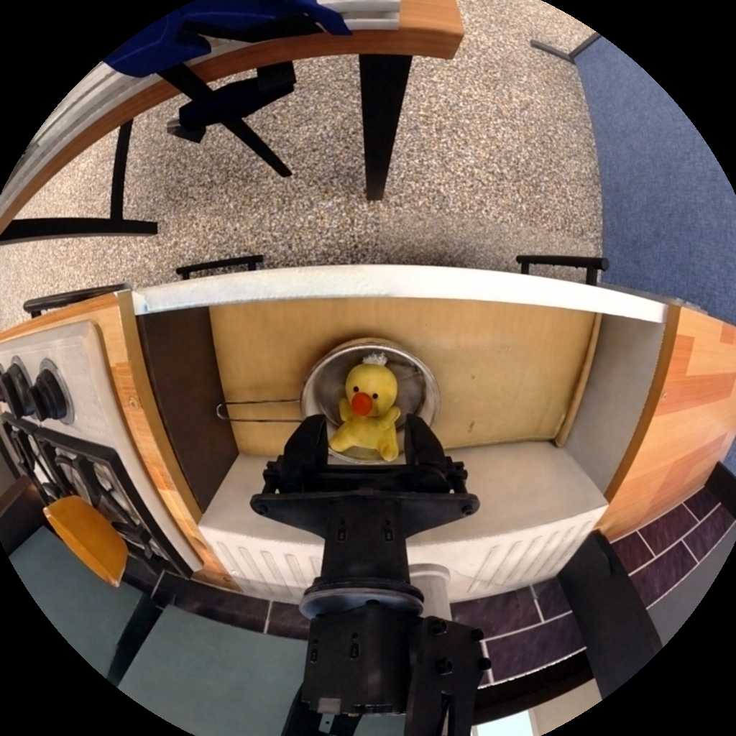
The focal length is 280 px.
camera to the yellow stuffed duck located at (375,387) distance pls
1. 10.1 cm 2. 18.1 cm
2.
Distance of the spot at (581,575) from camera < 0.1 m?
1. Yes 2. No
2.
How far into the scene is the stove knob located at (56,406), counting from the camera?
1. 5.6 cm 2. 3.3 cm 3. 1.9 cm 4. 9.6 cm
4.
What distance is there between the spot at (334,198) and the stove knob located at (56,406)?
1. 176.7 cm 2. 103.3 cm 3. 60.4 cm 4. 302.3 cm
3.
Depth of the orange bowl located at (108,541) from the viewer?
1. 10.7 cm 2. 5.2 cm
1.
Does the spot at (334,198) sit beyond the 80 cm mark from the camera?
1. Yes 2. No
2.
